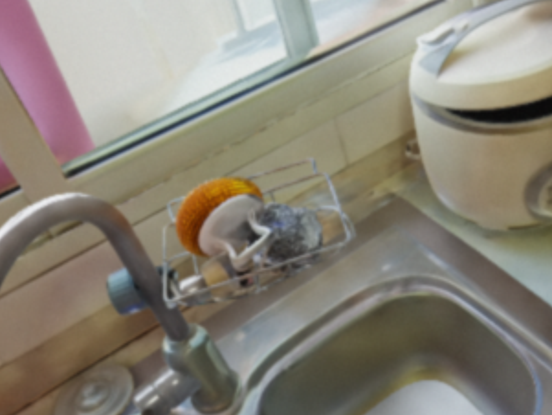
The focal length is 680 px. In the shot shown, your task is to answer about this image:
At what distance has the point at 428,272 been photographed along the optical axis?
2.788ft

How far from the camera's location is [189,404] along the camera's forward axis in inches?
32.20

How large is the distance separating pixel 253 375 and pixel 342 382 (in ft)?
0.443

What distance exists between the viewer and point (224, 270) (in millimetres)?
661

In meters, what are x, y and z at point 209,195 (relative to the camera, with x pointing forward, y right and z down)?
(0.656, -0.056, -0.012)

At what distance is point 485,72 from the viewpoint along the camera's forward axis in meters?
0.709

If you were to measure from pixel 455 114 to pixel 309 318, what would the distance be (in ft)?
0.996

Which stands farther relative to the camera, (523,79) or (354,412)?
(354,412)

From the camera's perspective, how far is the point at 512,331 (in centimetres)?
75.8

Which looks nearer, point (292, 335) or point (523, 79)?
point (523, 79)

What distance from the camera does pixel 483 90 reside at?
0.709 m

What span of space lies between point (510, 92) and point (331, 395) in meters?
0.449

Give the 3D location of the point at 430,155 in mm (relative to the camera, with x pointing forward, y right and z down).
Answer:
(839, 193, -65)

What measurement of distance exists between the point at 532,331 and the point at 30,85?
613 mm

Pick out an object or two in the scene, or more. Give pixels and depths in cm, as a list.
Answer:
- rice cooker [540,160]: 74.3 cm
- round metallic disc [107,384]: 85.6 cm
- wire sink caddy [167,276]: 69.6 cm

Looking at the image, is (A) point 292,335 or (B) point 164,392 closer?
(B) point 164,392

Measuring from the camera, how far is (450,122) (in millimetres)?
766

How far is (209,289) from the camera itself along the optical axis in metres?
0.654
